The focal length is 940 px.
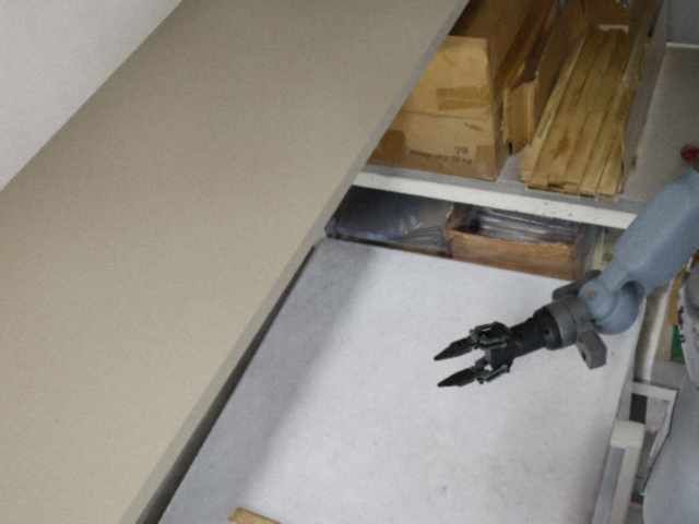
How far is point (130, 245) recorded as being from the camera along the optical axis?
3.730ft

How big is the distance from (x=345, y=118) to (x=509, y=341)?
0.45m

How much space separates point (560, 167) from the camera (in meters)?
1.77

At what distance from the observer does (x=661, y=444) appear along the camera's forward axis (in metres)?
1.13

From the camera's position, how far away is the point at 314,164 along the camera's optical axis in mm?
1193

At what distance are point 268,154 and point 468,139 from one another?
2.030 feet

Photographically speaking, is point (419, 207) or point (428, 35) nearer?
point (428, 35)

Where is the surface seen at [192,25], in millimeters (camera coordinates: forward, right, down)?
(1490, -248, -374)

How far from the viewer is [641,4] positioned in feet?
6.04

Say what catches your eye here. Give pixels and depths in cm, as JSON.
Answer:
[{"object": "cardboard box", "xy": [529, 95], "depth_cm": 170.1}, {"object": "wooden slat", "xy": [607, 47], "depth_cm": 200.7}]

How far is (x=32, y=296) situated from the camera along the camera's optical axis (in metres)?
1.10

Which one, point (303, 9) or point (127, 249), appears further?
point (303, 9)

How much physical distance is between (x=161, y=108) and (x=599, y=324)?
2.444 feet

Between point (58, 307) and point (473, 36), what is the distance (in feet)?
2.78

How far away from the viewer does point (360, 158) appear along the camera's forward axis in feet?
3.95

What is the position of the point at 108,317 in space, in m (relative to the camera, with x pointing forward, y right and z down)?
(1.055, -0.269, 0.062)

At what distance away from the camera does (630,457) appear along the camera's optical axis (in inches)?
62.33

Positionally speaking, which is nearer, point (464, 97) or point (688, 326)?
point (688, 326)
